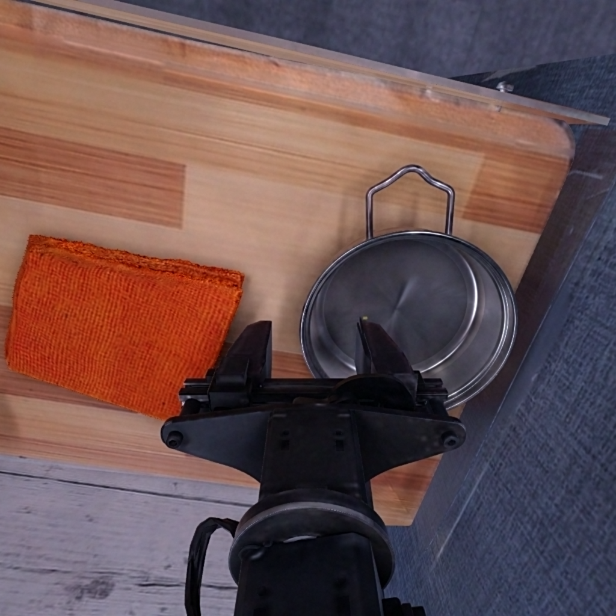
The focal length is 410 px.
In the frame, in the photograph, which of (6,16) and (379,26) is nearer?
(6,16)

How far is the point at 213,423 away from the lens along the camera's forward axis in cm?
13.5

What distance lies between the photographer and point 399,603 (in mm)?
89

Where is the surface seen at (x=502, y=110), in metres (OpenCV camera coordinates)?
(0.085, -0.086, 0.181)

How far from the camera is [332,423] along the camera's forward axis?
0.127 metres

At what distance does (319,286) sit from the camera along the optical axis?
0.611 ft

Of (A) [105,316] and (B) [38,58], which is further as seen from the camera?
(A) [105,316]

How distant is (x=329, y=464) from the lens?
11.2 centimetres

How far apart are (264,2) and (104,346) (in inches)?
26.23

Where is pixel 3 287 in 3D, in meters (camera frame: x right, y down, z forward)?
(-0.159, -0.011, 0.216)

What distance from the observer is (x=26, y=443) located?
0.263 metres

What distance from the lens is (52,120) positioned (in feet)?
0.597

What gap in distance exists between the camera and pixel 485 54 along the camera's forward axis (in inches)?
27.02

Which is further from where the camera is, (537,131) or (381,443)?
(537,131)

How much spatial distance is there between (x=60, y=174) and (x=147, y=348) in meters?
0.094

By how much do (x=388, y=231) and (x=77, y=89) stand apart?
149 mm

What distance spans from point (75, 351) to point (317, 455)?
16.8cm
